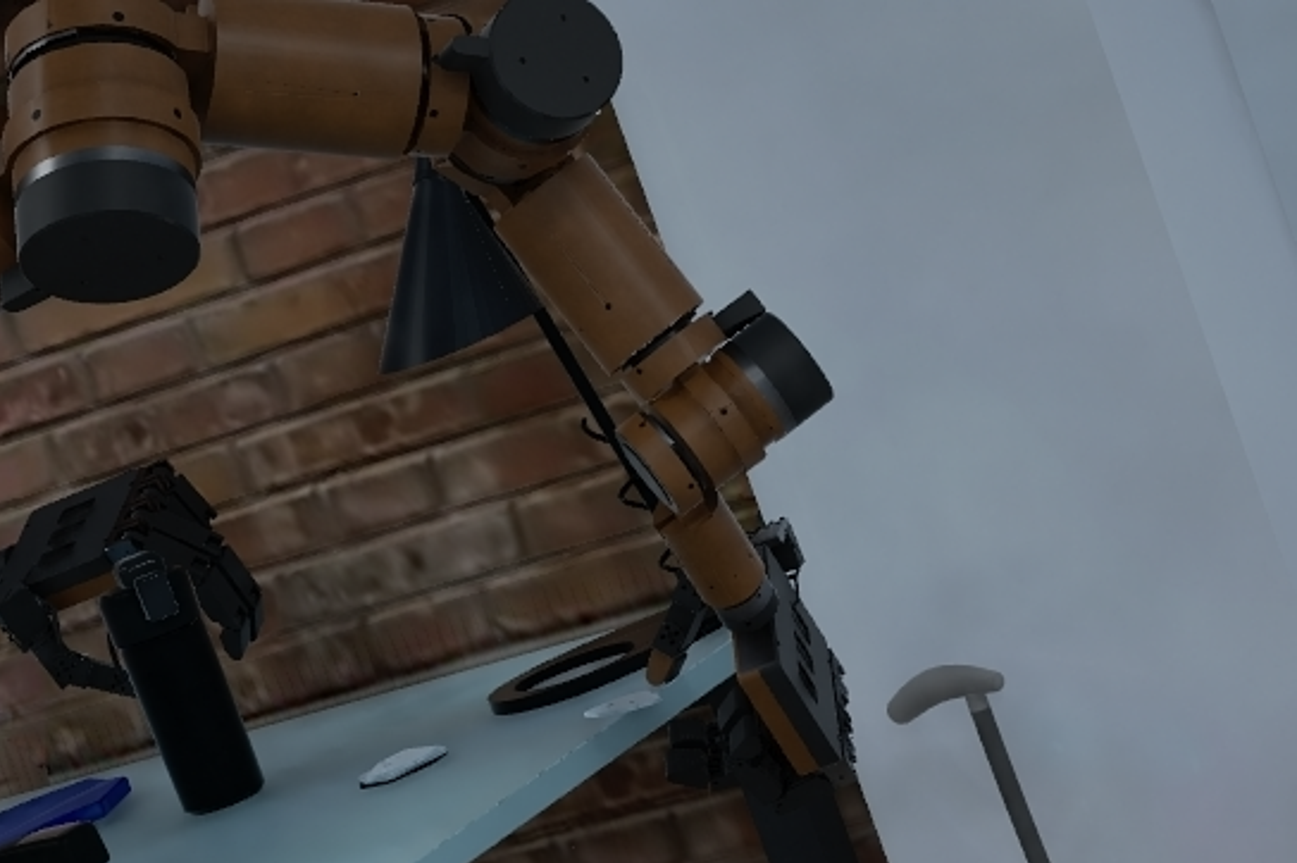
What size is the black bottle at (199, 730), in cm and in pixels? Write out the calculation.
Physical span ≈ 14.5 cm
Opposite edges: (161, 636), (229, 805)
Span in the image = sqrt((229 - 161)^2 + (805 - 636)^2) = 182 px
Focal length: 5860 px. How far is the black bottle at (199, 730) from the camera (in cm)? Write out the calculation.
Distance = focal length * physical span / span in the image = 5860 * 14.5 / 182 = 466.9 cm
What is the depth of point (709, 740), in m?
4.372
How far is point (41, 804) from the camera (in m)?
4.903
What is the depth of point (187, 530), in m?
4.776
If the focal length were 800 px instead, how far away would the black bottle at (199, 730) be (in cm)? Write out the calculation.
Distance = focal length * physical span / span in the image = 800 * 14.5 / 182 = 63.7 cm
